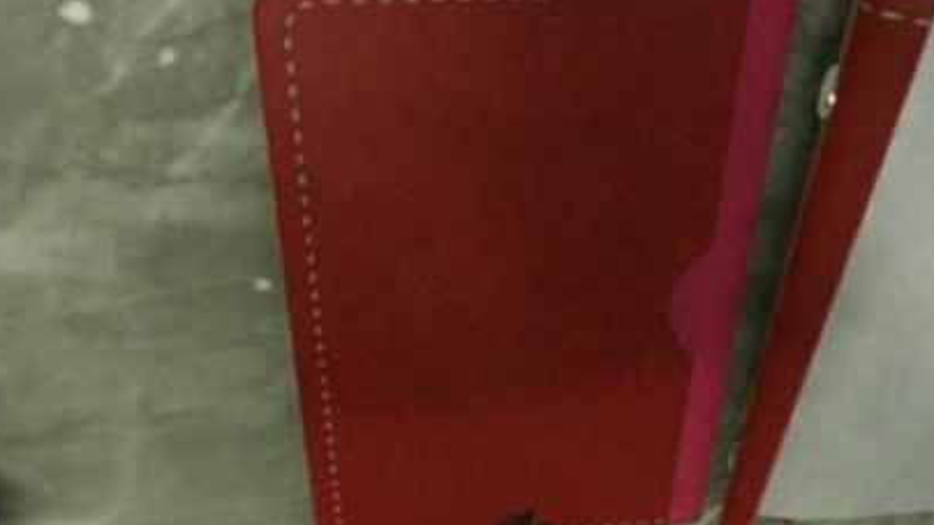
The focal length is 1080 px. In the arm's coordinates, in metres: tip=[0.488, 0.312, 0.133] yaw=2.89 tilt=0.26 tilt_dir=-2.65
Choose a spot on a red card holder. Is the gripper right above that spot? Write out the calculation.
Red card holder: pixel (463, 176)
Spot straight below the gripper: (473, 331)
Offset right in the picture ≈ 0.000 m
Offset up in the picture ≈ 0.027 m
Picture right, in the arm's axes = (cos(yaw), sin(yaw)) = (cos(2.89), sin(2.89)) = (-0.969, 0.249)
Picture up, in the arm's axes = (-sin(yaw), cos(yaw)) = (-0.249, -0.969)
Move = offset right × picture right + offset up × picture up = 0.000 × (-0.969, 0.249) + 0.027 × (-0.249, -0.969) = (-0.007, -0.026) m
Target = tip + move = (0.488, 0.312) + (-0.007, -0.026) = (0.481, 0.286) m
Distance to move = √((-0.007)² + (-0.026)²) = 0.027 m
Lined up (within 0.02 m)? 0.027 ≥ 0.02, so no
